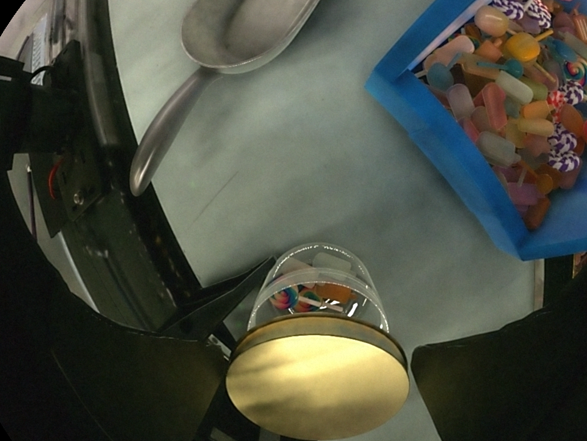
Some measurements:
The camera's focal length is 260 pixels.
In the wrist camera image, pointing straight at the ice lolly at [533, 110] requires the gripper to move up.
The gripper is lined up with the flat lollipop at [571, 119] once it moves 16.8cm right and 11.8cm up.
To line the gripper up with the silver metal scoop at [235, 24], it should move 6.2cm left and 18.7cm up.
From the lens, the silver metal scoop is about 14.3cm away.
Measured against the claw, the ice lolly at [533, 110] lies right.
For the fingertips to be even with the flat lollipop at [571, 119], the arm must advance 3.0cm.
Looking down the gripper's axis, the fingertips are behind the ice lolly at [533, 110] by 4.2cm.
